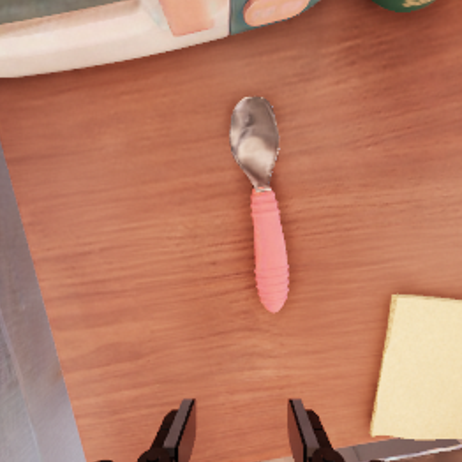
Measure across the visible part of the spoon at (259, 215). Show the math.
Actual size ≈ 13.2 cm
Edges: (250, 97), (267, 308)
Apparent size = sqrt((267 - 250)^2 + (308 - 97)^2) = 212 px
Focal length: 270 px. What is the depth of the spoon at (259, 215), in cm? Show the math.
Distance = focal length * actual size / apparent size = 270 * 13.2 / 212 = 16.8 cm
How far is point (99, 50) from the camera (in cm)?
15.2
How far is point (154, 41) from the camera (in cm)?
15.3
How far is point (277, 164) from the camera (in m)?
0.176
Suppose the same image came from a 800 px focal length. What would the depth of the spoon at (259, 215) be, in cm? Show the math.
Distance = focal length * actual size / apparent size = 800 * 13.2 / 212 = 49.8 cm
